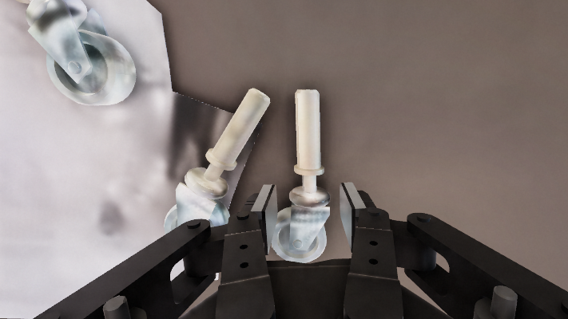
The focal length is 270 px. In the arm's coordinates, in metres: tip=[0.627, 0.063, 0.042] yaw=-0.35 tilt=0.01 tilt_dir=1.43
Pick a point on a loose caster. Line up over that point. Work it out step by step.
Loose caster: pixel (295, 245)
Spot straight below the gripper: (308, 191)
Error right in the image ≈ -0.009 m
Error up in the image ≈ -0.035 m
Image right, in the arm's axes = (cos(yaw), sin(yaw)) = (cos(-0.35), sin(-0.35)) = (0.939, -0.343)
Image up, in the arm's axes = (-sin(yaw), cos(yaw)) = (0.343, 0.939)
Move = error right · image right + error up · image up = -0.009 · (0.939, -0.343) + (-0.035) · (0.343, 0.939) = (-0.020, -0.030) m
Goal = tip + move = (0.627, 0.063) + (-0.020, -0.030) = (0.607, 0.033) m
Distance to move = √((-0.020)² + (-0.030)²) = 0.036 m
Already lined up (within 0.02 m)? 0.036 ≥ 0.02, so no
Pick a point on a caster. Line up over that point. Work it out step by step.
Caster: pixel (199, 183)
Spot straight below the gripper: (308, 191)
Error right in the image ≈ -0.063 m
Error up in the image ≈ 0.011 m
Image right, in the arm's axes = (cos(yaw), sin(yaw)) = (cos(-0.35), sin(-0.35)) = (0.939, -0.343)
Image up, in the arm's axes = (-sin(yaw), cos(yaw)) = (0.343, 0.939)
Move = error right · image right + error up · image up = -0.063 · (0.939, -0.343) + 0.011 · (0.343, 0.939) = (-0.055, 0.032) m
Goal = tip + move = (0.627, 0.063) + (-0.055, 0.032) = (0.572, 0.095) m
Distance to move = √((-0.055)² + 0.032²) = 0.064 m
Already lined up (within 0.02 m)? 0.064 ≥ 0.02, so no
